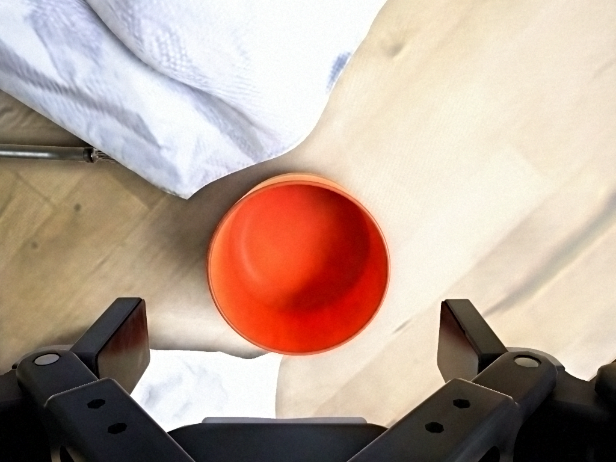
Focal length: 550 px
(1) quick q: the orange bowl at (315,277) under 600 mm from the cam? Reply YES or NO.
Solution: YES.
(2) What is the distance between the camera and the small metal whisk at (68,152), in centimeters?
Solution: Its depth is about 24.6 cm.
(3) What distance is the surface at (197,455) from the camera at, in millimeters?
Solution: Close to 88 mm.
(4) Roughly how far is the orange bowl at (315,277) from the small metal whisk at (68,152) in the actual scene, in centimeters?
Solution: approx 12.7 cm
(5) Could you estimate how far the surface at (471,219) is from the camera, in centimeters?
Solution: I'd say 26.7 cm.
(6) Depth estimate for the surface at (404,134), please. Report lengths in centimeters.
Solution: Depth: 25.7 cm.
